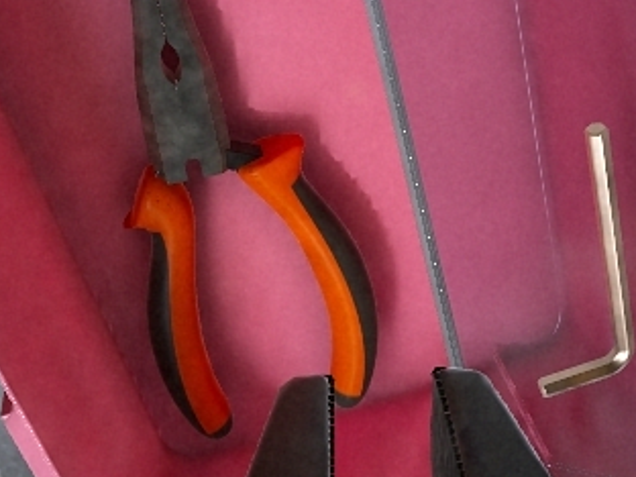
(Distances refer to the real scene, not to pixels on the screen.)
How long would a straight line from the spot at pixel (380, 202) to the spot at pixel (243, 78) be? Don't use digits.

fifty-seven millimetres

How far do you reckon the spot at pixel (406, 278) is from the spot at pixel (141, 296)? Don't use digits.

seventy-nine millimetres

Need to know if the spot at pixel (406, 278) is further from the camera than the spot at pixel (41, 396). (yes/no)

yes

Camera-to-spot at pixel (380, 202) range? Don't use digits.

two hundred eighty-one millimetres

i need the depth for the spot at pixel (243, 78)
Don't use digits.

two hundred fifty-two millimetres

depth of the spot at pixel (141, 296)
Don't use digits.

two hundred eighty-four millimetres

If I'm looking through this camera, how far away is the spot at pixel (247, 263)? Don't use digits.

two hundred eighty-five millimetres

